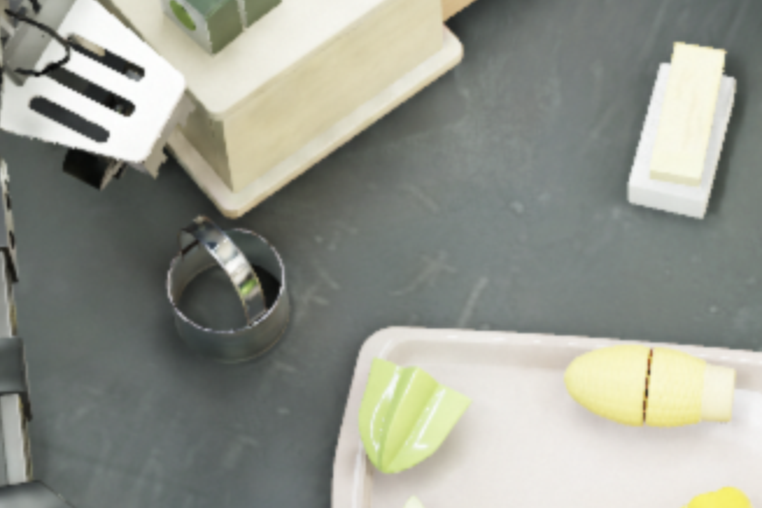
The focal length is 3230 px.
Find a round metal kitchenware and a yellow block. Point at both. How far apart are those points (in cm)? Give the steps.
Round metal kitchenware: at (262, 327), depth ~ 154.0 cm
Yellow block: at (681, 136), depth ~ 157.0 cm
Offset across the image ~ 22.3 cm
Depth offset = 157.0 - 154.0 = 3.0 cm
Distance = sqrt(offset across the image**2 + depth offset**2) = sqrt(22.3**2 + 3.0**2) = 22.5 cm
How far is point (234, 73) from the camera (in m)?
1.516
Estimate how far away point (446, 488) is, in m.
1.514
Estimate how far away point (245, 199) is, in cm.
159.4
